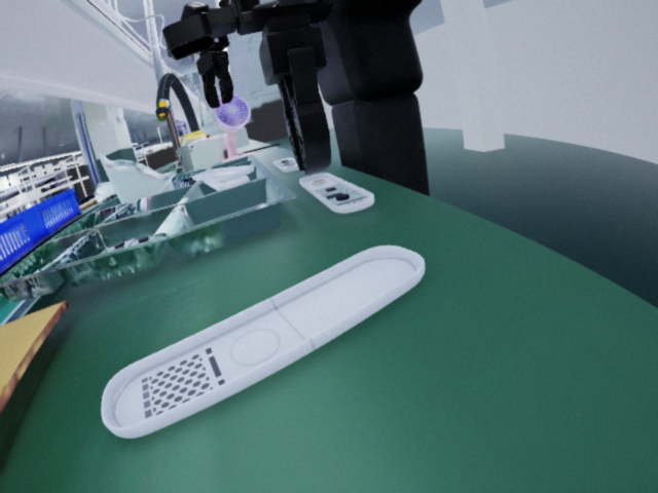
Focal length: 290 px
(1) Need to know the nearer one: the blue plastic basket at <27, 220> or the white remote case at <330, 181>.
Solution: the white remote case
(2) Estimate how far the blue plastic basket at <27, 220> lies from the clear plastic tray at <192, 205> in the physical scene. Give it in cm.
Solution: around 67 centimeters
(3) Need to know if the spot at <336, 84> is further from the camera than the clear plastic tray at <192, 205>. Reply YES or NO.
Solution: YES
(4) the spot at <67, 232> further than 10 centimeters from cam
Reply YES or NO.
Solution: YES
